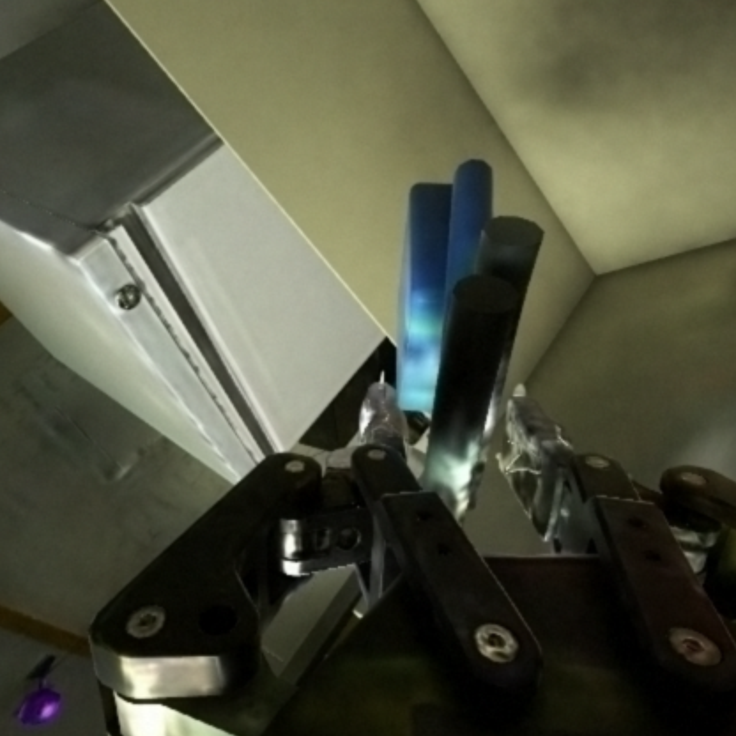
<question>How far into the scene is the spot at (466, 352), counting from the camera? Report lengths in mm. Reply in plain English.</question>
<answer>The spot at (466, 352) lies at roughly 129 mm from the camera.</answer>
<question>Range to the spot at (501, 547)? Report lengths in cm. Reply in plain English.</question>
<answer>In this image, the depth of the spot at (501, 547) is roughly 26.6 cm.</answer>
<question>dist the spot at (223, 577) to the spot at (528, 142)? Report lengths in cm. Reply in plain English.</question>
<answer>As the crow flies, the spot at (223, 577) to the spot at (528, 142) is 36.0 cm.</answer>
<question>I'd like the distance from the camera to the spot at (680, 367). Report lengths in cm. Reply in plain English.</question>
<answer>The spot at (680, 367) sits 28.3 cm from the camera.</answer>
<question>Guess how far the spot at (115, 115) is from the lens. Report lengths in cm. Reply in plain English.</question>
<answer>Looking through the camera, the spot at (115, 115) is about 51.1 cm away.</answer>
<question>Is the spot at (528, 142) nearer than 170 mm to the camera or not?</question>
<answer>No</answer>
